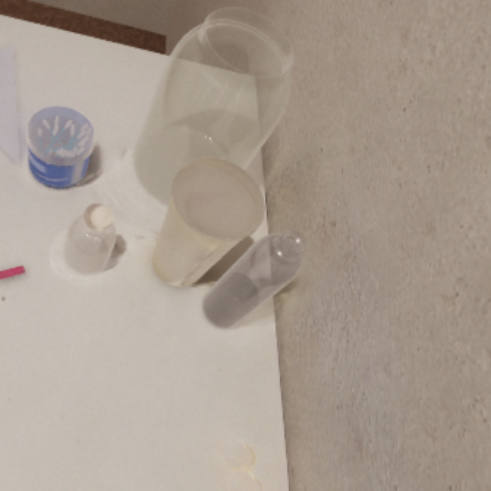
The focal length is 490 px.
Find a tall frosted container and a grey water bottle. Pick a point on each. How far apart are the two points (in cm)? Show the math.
Tall frosted container: at (235, 208), depth: about 51.6 cm
Grey water bottle: at (270, 263), depth: about 47.2 cm
Difference in the image plane: about 6.2 cm
Depth difference = 51.6 - 47.2 = 4.4 cm
Straight-line distance = sqrt(difference in the image plane^2 + depth difference^2) = sqrt(6.2^2 + 4.4^2) = 7.6 cm
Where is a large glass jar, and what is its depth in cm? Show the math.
Position in the image: (198, 90)
Edges: (158, 81), (268, 136)
Size in the image = sqrt((268 - 158)^2 + (136 - 81)^2) = 123 px
True size: about 13.7 cm
Distance from the camera = focal length * true size / size in the image = 490 * 13.7 / 123 = 54.6 cm
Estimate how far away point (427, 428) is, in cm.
35.0
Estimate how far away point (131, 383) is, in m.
0.548
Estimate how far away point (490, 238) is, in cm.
31.6
